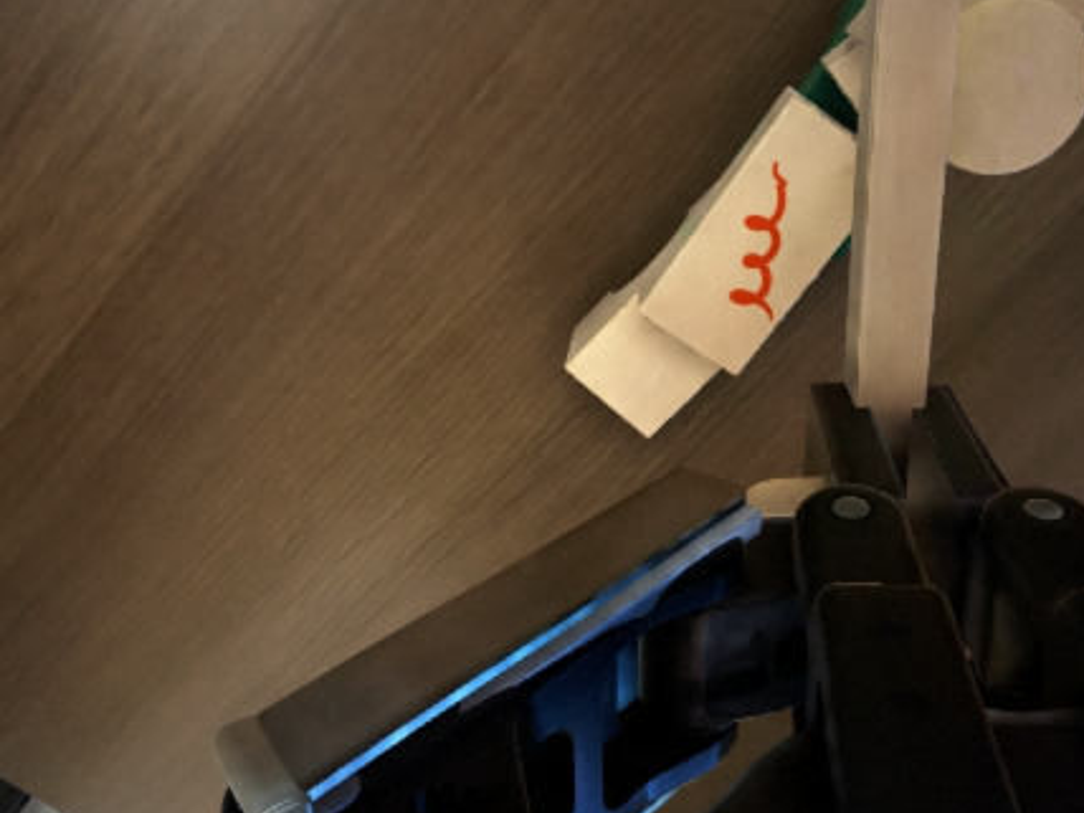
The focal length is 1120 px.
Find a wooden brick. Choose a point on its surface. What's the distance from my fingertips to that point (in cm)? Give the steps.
Where the fingertips would meet: pixel (872, 443), depth ≈ 16.9 cm
Wooden brick: pixel (882, 231), depth ≈ 14.5 cm
Ahead = object depth - fingertip depth = 14.5 - 16.9 = -2.4 cm
Right of the fingertips ≈ -0.3 cm
Down from the fingertips ≈ -2.9 cm
Total distance = sqrt(ahead^2 + right^2 + down^2) = sqrt((-2.4)^2 + (-0.3)^2 + (-2.9)^2) = 3.8 cm
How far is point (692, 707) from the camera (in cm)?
11.9
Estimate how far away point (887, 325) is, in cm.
15.0
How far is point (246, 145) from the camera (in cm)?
29.1
